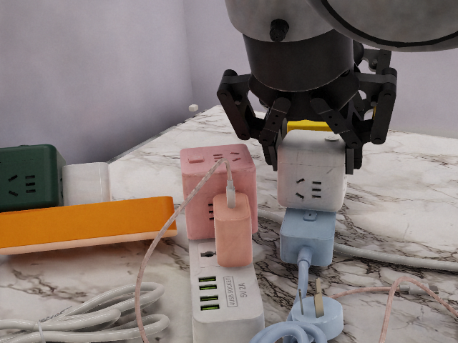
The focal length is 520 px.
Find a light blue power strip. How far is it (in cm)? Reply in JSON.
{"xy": [309, 236], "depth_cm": 41.3}
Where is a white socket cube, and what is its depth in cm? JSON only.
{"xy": [312, 162], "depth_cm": 43.6}
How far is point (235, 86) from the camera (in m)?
0.41
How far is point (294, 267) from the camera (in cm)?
44.1
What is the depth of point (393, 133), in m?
0.71
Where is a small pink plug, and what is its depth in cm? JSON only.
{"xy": [237, 235], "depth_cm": 37.9}
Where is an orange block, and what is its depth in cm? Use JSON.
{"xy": [39, 232], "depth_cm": 43.5}
